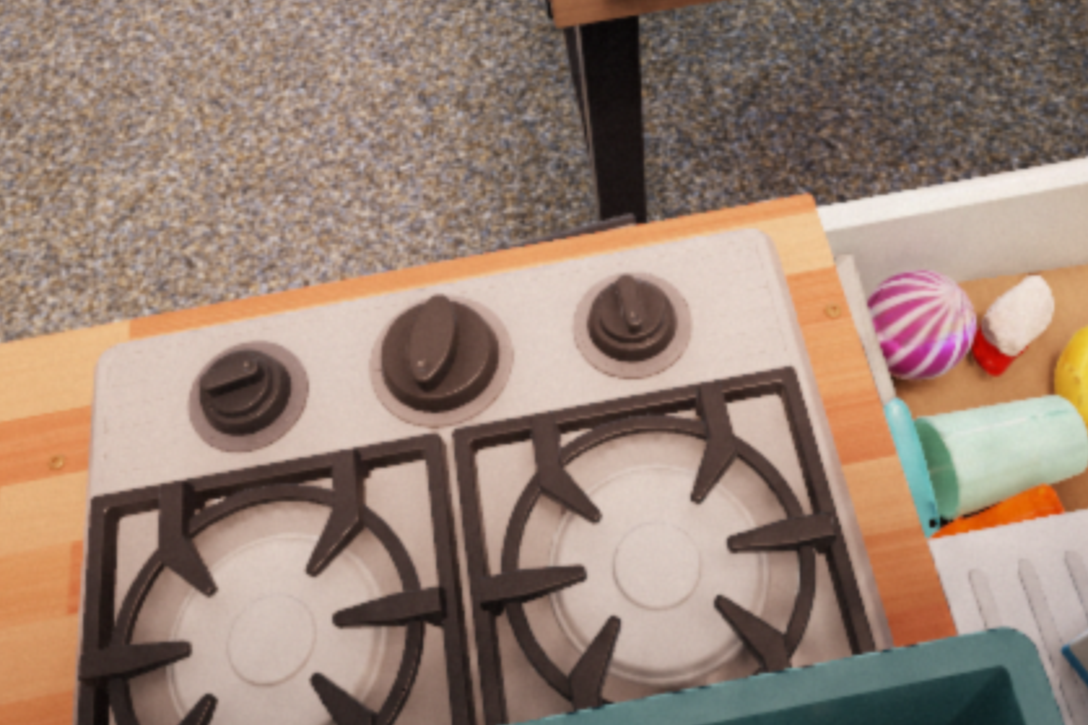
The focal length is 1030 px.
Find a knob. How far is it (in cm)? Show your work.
Position in the image: (424, 346)
Endpoints: (395, 399), (479, 314)
Size in pixels = √((479 - 395)² + (399 - 314)²) = 120 px
Physical size ≈ 4.8 cm
Distance = focal length × physical size / size in pixels = 1030 × 4.8 / 120 = 41.2 cm
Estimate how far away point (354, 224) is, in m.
1.112
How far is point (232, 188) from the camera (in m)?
1.145
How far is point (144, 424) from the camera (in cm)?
41.8
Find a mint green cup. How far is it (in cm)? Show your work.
Position in the image: (1003, 453)
Endpoints: (994, 405), (1018, 493)
Size in pixels = √((1018 - 994)² + (493 - 405)²) = 91 px
Physical size ≈ 4.0 cm
Distance = focal length × physical size / size in pixels = 1030 × 4.0 / 91 = 45.3 cm
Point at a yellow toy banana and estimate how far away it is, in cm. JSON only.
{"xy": [1078, 367], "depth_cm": 48.6}
